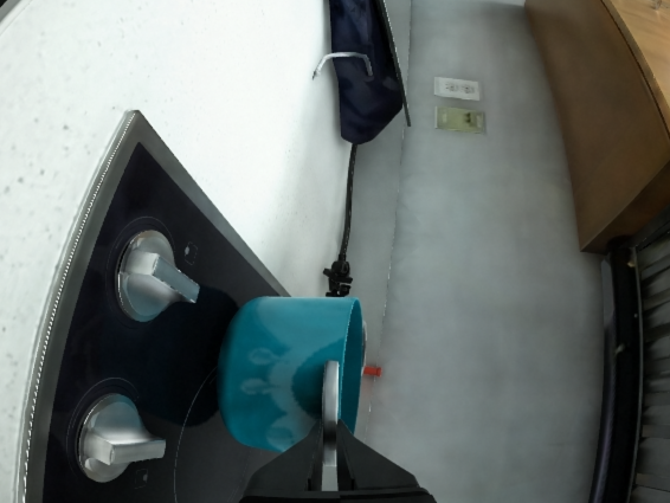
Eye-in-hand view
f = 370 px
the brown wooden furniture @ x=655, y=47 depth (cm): 39.8
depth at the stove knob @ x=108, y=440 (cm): 10.9
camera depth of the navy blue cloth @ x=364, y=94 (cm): 50.0
